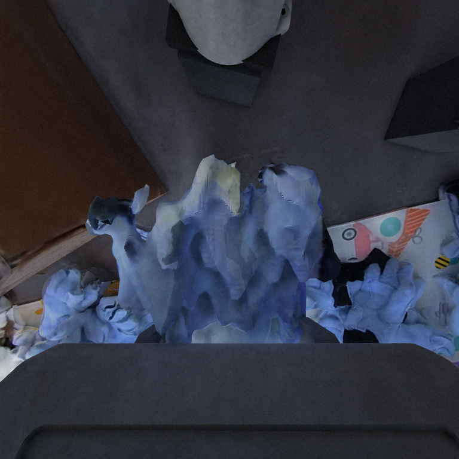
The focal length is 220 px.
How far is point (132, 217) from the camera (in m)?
0.133
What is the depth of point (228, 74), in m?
0.386
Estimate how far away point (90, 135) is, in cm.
37.4
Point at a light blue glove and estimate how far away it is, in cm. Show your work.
Pixel: (253, 281)
Edges: (117, 298), (324, 223)
Span in pixels = sqrt((324 - 117)^2 + (298 - 223)^2) = 220 px
True span: about 13.0 cm
Depth = focal length * true span / span in pixels = 220 * 13.0 / 220 = 13.0 cm
